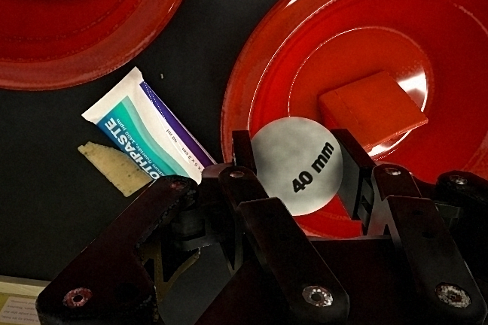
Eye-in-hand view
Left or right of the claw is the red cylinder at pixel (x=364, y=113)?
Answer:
Right
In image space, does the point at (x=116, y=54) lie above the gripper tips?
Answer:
Yes
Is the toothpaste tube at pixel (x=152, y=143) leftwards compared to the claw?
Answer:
Yes
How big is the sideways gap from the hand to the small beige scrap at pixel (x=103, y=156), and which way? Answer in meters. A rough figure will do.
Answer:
Left: 0.11 m
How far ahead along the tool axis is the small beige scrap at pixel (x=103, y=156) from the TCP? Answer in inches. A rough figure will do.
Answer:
3 in
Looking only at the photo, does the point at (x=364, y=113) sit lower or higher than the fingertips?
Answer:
Higher
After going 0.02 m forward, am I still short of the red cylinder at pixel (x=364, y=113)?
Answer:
Yes
